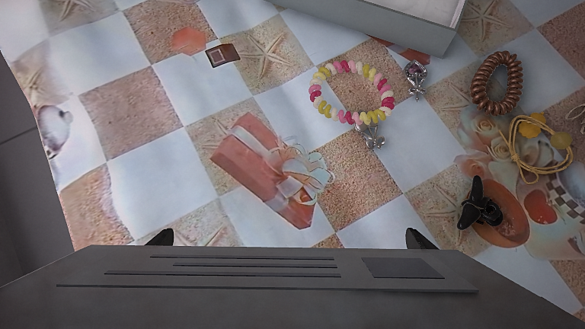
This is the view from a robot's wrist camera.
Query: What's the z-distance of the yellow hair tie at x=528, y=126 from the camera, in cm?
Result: 32.4 centimetres.
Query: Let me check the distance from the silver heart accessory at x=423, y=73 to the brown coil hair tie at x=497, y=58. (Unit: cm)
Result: 6.3 centimetres.
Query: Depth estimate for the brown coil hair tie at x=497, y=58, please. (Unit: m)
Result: 0.335 metres.
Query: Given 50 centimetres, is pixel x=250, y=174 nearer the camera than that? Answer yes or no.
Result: Yes.
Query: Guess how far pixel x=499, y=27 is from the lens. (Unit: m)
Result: 0.360 metres.
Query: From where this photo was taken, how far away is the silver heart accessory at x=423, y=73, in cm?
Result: 33.9 centimetres.
